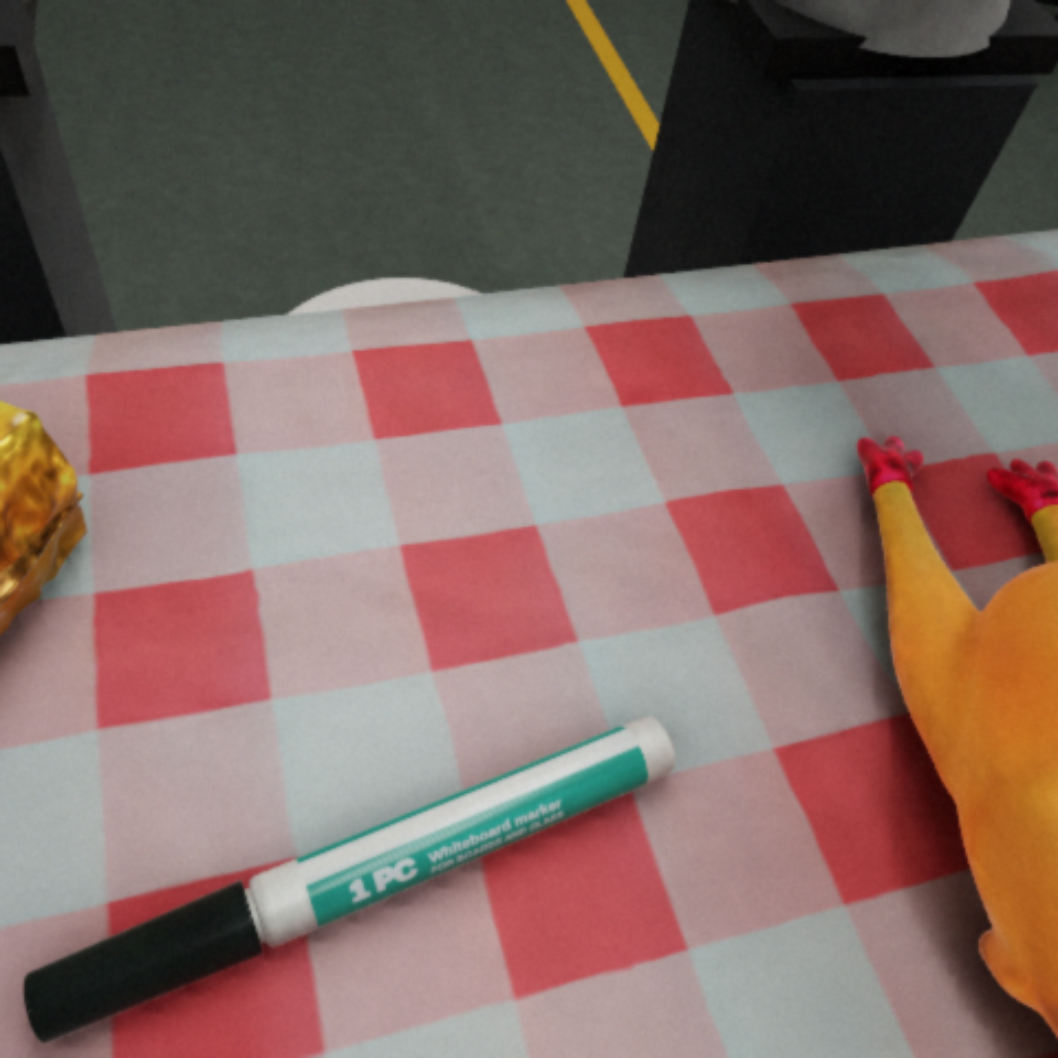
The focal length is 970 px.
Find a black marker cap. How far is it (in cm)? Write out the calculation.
Position in the image: (120, 981)
Edge pixels: (126, 930), (155, 998)
Apparent size = sqrt((155 - 126)**2 + (998 - 930)**2) = 74 px
True size ~ 1.5 cm
Distance = focal length * true size / apparent size = 970 * 1.5 / 74 = 19.7 cm
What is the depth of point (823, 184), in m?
0.525
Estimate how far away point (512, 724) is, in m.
0.249
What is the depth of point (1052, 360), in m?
0.360
